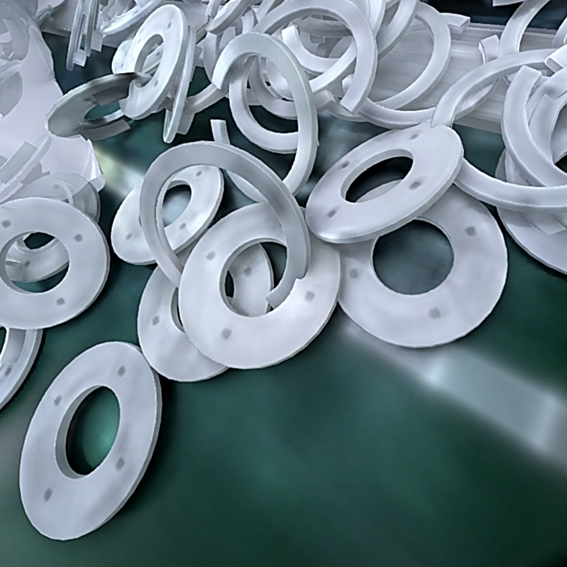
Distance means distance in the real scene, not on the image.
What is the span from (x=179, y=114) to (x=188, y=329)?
0.248 ft

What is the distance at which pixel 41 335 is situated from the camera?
143 mm

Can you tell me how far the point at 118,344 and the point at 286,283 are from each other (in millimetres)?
59

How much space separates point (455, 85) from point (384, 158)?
29mm

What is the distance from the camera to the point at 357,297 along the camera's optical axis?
3.09 inches

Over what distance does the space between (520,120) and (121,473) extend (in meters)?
0.134

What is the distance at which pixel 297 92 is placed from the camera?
74mm

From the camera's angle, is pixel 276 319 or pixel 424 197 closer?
pixel 424 197

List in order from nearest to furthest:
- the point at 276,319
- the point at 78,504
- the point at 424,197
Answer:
the point at 424,197 < the point at 276,319 < the point at 78,504

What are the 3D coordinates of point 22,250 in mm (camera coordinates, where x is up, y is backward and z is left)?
(19, -144, 93)

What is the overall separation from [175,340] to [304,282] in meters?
0.044

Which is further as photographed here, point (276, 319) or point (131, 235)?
point (131, 235)

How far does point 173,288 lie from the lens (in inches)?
4.30

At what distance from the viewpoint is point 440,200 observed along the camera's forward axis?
2.81 inches

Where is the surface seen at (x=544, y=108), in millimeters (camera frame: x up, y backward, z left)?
(42, -52, -63)

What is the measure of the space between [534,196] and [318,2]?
0.085m

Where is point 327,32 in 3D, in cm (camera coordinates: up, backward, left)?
(9.2, -9.1, -1.7)

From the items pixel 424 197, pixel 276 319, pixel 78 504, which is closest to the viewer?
pixel 424 197

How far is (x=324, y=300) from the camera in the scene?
0.078 m

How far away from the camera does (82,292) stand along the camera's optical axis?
0.430 ft

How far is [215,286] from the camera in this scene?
91 millimetres

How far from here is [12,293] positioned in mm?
133
